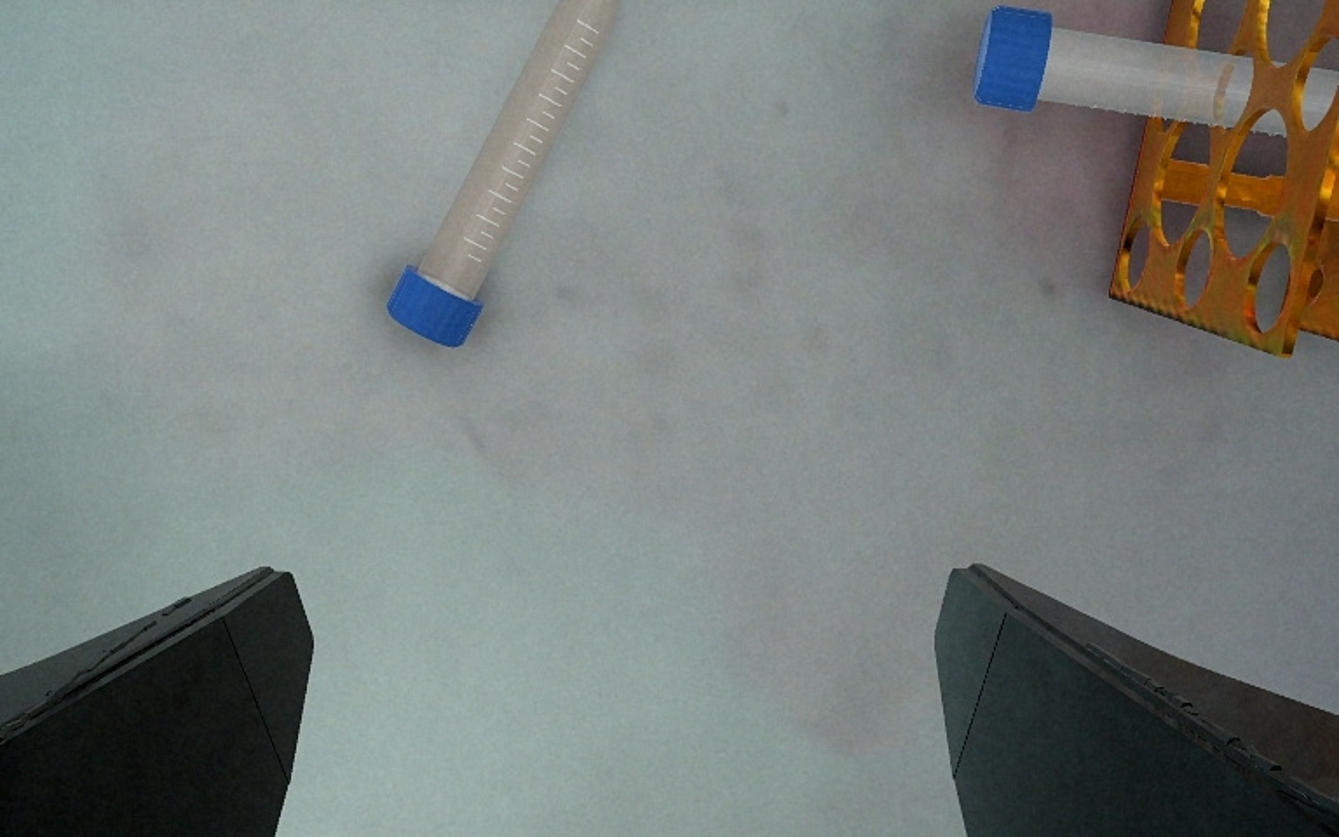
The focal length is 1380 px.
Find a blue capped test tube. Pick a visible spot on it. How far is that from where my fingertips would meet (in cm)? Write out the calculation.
Where the fingertips would meet: at (617, 551), depth ≈ 12.2 cm
Blue capped test tube: at (1088, 75), depth ≈ 29.2 cm
Ahead = object depth − fingertip depth = 29.2 − 12.2 = 17.0 cm
Right of the fingertips ≈ 9.3 cm
Down from the fingertips ≈ -8.4 cm
Total distance = √(ahead² + right² + down²) = √(17.0² + 9.3² + (-8.4)²) = 21.1 cm
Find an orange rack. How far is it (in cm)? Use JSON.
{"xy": [1317, 236], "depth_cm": 25.1}
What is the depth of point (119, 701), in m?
0.087
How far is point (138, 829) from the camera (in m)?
0.090
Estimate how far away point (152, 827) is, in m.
0.092
